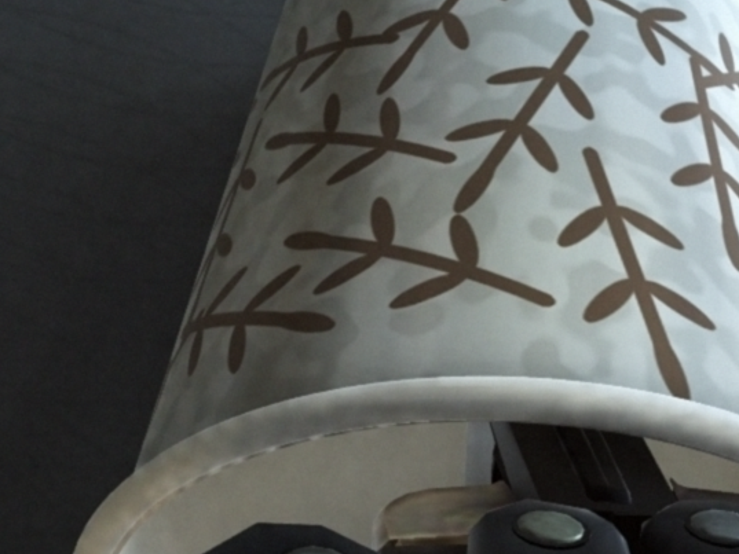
Which is farther out, the point at x=116, y=366 or the point at x=564, y=244? Answer: the point at x=116, y=366
Which has the lower depth value, the point at x=328, y=160 or the point at x=84, y=11? Answer: the point at x=328, y=160
So how far away from us is the point at x=468, y=83 in this picture? Answer: about 17.5 centimetres
Estimate the distance that separates the point at x=468, y=83 and the point at x=328, y=160. Answer: about 1.7 centimetres
what depth is the point at x=447, y=162 at Answer: about 16.6 centimetres
Given 30 centimetres, is the point at x=164, y=425 nearer the camera than that? Answer: yes
